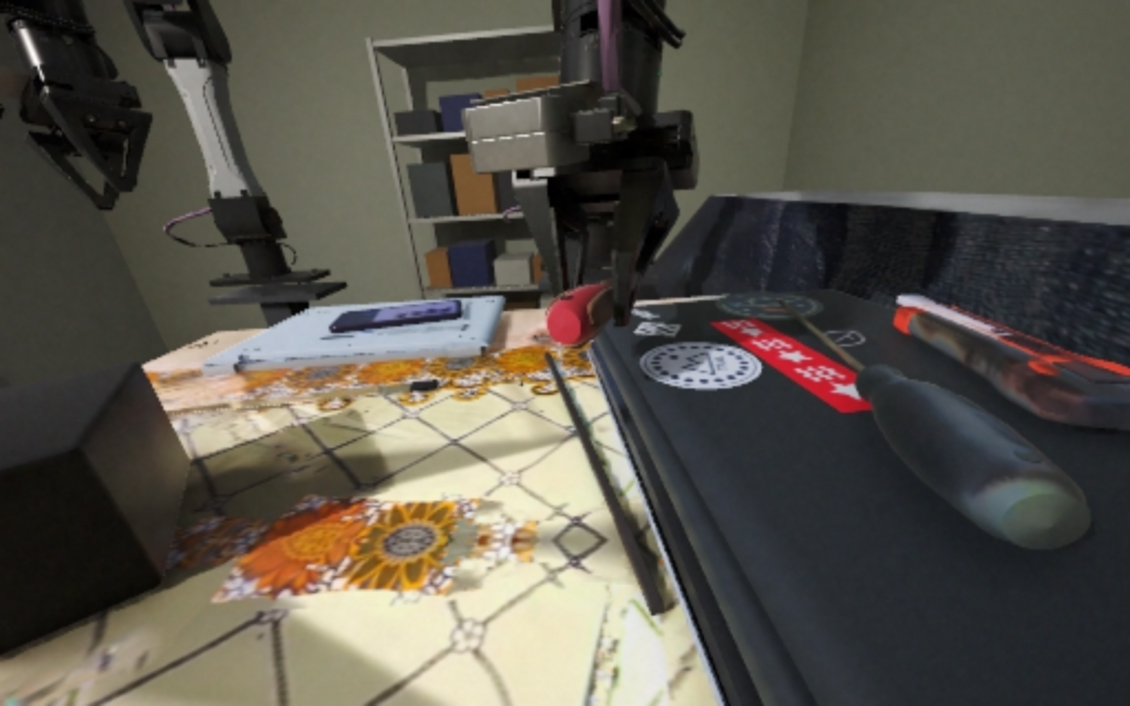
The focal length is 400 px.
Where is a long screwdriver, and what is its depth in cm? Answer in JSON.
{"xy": [1040, 517], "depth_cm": 10.9}
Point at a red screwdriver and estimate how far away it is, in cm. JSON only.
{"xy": [572, 312], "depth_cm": 19.2}
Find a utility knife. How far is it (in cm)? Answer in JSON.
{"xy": [998, 358], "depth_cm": 20.7}
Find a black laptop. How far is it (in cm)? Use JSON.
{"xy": [687, 581], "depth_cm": 16.1}
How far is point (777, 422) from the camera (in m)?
0.19
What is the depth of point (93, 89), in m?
0.38
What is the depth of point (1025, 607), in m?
0.11
